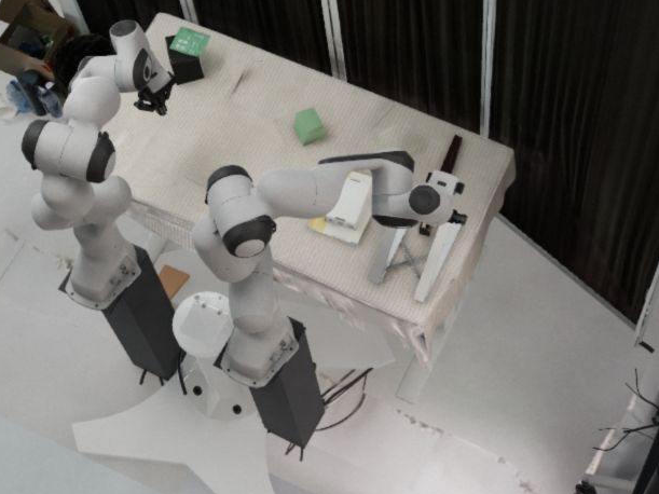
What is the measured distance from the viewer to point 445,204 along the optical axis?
9.846 ft

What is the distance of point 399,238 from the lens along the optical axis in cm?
354.3

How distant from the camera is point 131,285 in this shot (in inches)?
142.00

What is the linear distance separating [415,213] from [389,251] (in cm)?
57.4

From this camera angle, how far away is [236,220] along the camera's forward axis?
9.211 feet

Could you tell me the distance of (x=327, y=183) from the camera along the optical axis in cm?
288.0

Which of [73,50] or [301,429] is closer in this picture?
[301,429]

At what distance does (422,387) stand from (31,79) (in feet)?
5.518

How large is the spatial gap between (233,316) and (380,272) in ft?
1.767

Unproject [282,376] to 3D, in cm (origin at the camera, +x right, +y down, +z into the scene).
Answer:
(-12.8, 35.0, 349.2)

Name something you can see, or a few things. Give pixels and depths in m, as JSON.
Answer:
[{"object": "flat green rectangle", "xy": [194, 38], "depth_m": 3.775}, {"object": "green block", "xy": [309, 132], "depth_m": 3.661}, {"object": "folded long grey stand", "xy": [442, 250], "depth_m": 3.516}]

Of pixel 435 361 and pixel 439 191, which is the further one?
pixel 435 361

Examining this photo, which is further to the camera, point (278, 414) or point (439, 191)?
point (278, 414)

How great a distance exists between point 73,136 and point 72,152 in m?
0.040

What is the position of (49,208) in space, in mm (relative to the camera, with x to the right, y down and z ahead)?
(-693, -95, 3205)

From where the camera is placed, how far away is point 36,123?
2.959m

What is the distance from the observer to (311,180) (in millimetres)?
2855

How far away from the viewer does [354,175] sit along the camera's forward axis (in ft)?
11.951
